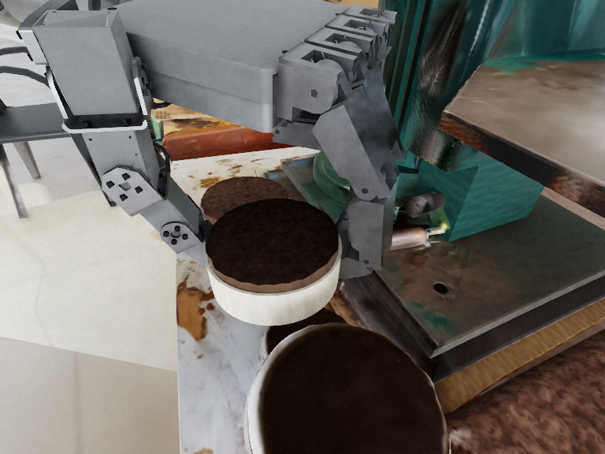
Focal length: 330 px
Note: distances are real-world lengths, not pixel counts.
Input: Tell me how far it is between the spot at [231, 67] and the spot at [79, 145]. No need to be exact.
Output: About 1.79 metres
Input: Figure out whether the spot at [83, 120] or the spot at [420, 102] is nearer the camera.
Output: The spot at [83, 120]
Input: If you measured from the camera, would the spot at [79, 145] or the spot at [231, 67] be closer?
Output: The spot at [231, 67]
Input: Need depth of the spot at [581, 327] from the camera. No need to be exact.
Output: About 0.36 metres
Input: How far from the camera would you say the spot at [346, 158] is? No need to be exact.
Output: About 0.17 metres
Input: Straight-line distance, the spot at [581, 327] to the spot at [83, 120]? No need to be exact.
Output: About 0.49 metres
